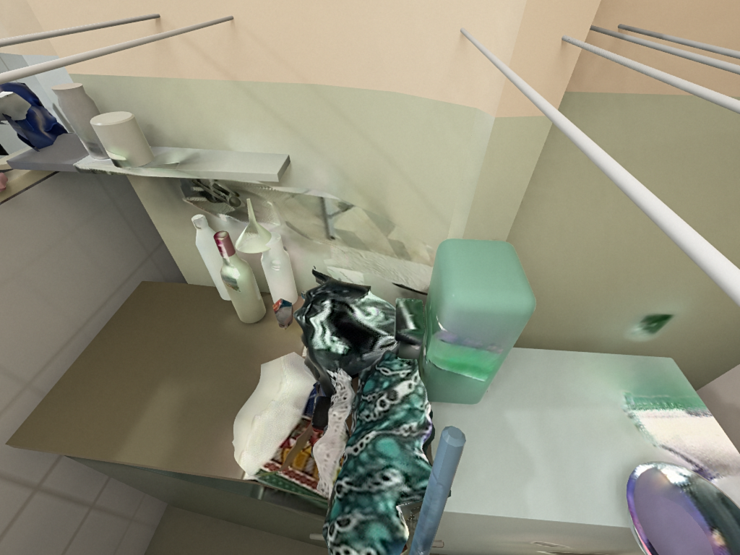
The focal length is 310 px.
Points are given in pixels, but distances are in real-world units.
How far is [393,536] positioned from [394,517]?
0.023m

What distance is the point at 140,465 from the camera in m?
0.694

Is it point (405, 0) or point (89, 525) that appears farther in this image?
point (89, 525)

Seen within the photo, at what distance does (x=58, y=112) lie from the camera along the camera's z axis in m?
0.900

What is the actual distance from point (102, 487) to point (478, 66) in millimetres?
1523

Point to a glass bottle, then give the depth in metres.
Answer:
(232, 278), 0.823 metres

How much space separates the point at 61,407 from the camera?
771mm

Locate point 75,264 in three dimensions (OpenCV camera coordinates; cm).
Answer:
(-82.6, -3.7, 87.4)

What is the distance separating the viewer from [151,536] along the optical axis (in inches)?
47.95

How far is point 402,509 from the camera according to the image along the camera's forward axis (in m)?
0.614

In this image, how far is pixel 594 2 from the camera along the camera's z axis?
1.329ft

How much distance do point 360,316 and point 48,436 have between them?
775mm

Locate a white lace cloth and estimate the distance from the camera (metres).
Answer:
(337, 426), 0.642 metres

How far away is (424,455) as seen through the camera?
0.521 meters

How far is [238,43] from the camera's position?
59.4cm

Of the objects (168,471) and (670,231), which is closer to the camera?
(670,231)

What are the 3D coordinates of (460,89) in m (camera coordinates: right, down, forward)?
(0.152, -0.315, 0.523)

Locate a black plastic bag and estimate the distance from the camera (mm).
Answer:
[352, 346], 709 mm

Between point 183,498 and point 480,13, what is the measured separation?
4.549 ft
